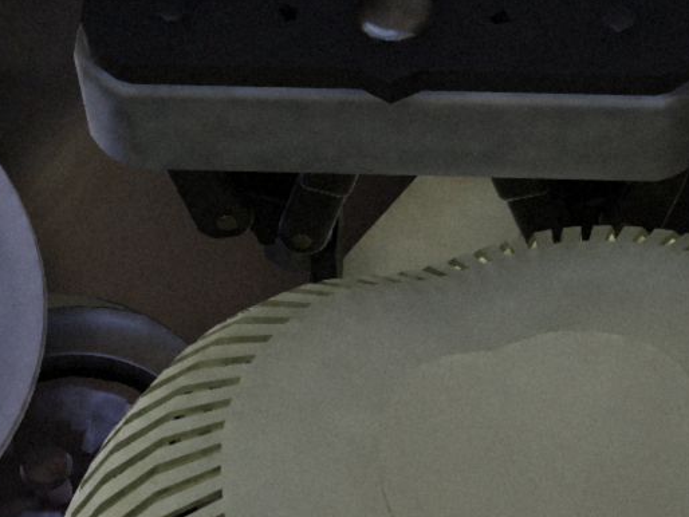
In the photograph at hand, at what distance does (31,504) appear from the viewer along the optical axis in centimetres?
66.2

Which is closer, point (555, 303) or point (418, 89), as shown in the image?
point (418, 89)

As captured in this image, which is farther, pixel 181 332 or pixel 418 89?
pixel 181 332

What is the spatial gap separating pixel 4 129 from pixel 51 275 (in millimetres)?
54

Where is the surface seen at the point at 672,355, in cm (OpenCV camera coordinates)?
(6.7, 2.0, 51.8)

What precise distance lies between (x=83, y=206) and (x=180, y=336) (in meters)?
0.052

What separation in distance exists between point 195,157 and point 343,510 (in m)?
0.076

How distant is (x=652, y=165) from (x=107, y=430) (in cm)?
23.8

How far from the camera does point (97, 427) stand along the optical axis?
2.227ft

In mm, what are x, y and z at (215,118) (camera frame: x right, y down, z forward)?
(-25, -27, 481)

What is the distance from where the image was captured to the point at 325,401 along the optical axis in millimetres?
515

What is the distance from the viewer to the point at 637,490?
0.500 m

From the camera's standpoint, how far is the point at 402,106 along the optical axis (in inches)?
18.68

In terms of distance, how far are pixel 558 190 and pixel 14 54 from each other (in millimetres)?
202

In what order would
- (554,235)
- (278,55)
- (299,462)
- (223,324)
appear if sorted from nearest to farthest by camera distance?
1. (278,55)
2. (299,462)
3. (223,324)
4. (554,235)

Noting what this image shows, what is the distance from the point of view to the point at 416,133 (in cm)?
48.1

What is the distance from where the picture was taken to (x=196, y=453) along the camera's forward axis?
52.0 cm

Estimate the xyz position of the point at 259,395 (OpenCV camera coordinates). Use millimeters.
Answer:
(-17, 28, 520)

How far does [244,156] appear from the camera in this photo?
0.490m

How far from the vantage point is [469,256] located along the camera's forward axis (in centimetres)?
54.8

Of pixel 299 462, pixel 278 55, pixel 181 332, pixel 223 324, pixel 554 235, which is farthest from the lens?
pixel 181 332

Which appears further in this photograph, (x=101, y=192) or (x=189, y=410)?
(x=101, y=192)

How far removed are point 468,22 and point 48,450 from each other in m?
0.226
